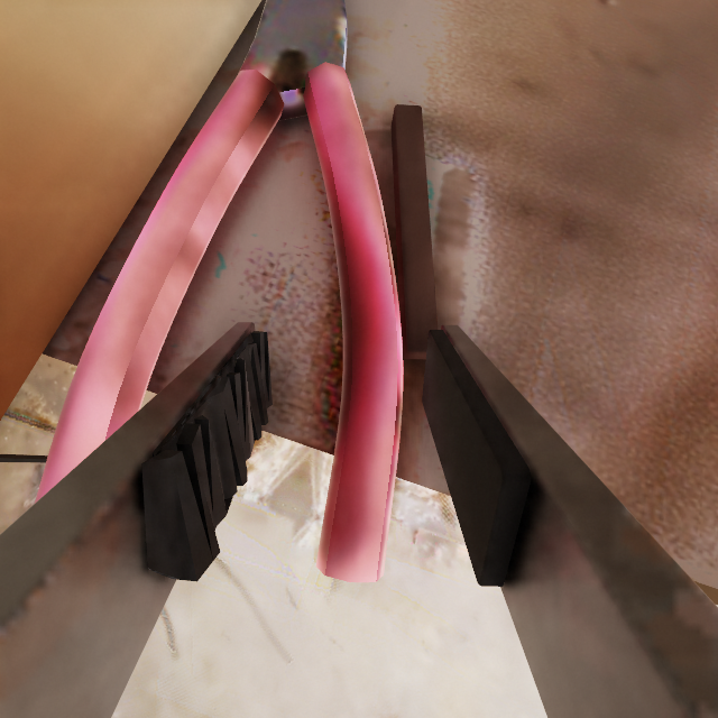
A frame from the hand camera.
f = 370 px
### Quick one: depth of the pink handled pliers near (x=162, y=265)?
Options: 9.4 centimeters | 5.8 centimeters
9.4 centimeters

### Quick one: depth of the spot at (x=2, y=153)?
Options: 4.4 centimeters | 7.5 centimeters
7.5 centimeters

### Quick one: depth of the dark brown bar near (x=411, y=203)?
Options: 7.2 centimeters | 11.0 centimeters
11.0 centimeters

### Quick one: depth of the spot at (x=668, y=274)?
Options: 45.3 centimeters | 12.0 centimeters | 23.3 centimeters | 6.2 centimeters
12.0 centimeters

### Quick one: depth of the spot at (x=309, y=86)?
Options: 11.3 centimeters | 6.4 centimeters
11.3 centimeters

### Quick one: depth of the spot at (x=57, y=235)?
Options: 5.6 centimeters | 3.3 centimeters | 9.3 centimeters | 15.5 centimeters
9.3 centimeters

